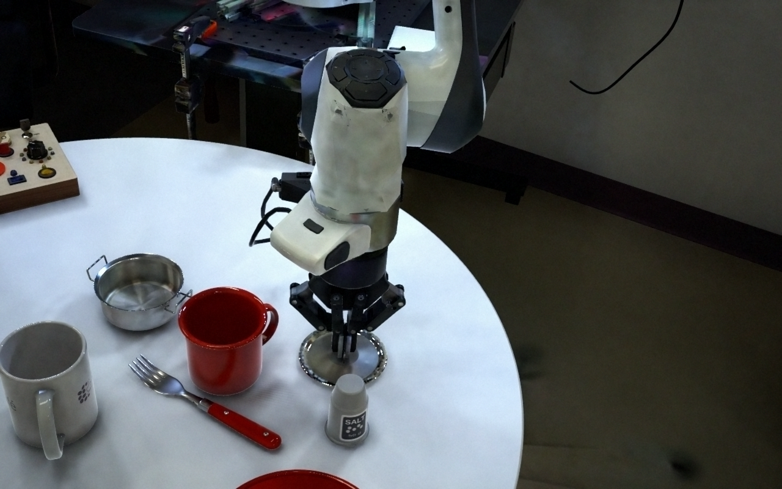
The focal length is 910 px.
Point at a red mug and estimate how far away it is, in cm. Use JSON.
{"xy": [235, 332], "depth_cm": 100.9}
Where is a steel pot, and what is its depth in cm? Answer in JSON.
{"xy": [152, 302], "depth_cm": 106.5}
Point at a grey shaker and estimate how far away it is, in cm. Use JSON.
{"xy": [351, 421], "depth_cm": 90.5}
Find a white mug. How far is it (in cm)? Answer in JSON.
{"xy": [53, 416], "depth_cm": 83.1}
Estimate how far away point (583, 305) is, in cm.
224.5
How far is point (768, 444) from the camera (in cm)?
194.6
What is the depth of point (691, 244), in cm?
247.9
